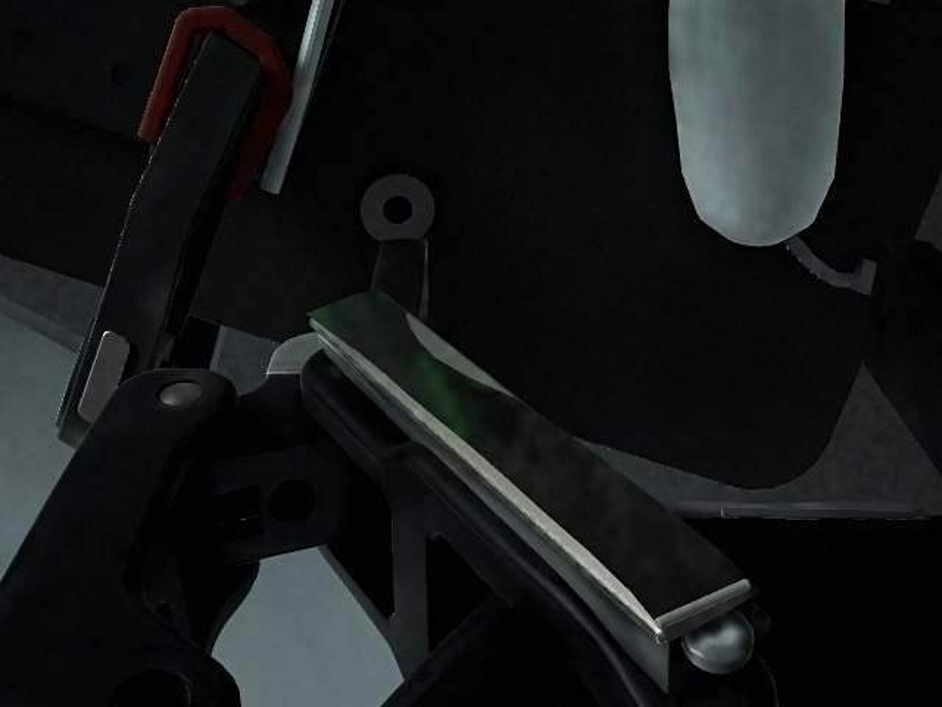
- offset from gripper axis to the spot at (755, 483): 6 cm to the right, then 11 cm down.
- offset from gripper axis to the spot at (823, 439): 7 cm to the right, then 10 cm down.
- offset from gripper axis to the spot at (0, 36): 15 cm to the left, then 1 cm up.
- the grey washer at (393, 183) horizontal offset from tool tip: 5 cm to the left.
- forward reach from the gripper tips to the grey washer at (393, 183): 11 cm.
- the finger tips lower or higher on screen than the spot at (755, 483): Higher.
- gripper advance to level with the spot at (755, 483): 9 cm.
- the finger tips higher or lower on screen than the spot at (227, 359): Higher.
